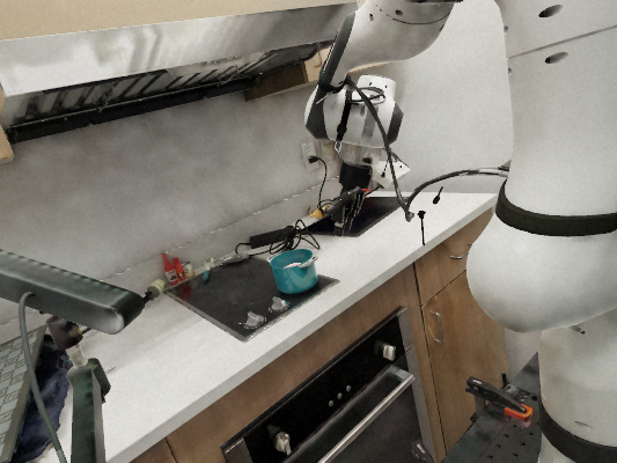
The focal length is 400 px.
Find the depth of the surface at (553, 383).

43.6 centimeters

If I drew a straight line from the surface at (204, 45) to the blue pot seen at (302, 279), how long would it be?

55.9 centimeters

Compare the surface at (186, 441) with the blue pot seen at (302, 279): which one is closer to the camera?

The surface at (186, 441)

